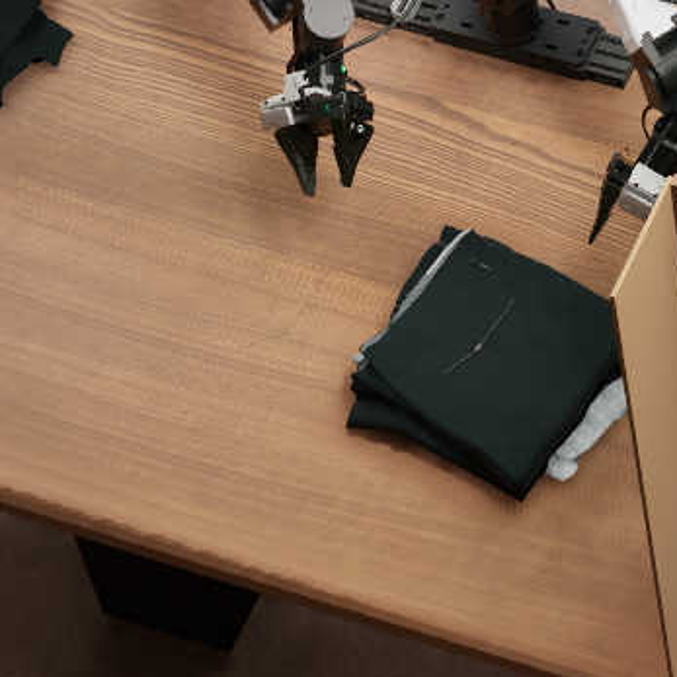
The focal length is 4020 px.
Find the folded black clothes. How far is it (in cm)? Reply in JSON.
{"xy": [475, 322], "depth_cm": 453.7}
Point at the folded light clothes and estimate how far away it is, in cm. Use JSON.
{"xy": [584, 434], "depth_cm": 450.0}
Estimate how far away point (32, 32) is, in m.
4.91
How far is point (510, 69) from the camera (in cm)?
482.6
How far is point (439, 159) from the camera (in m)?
4.76
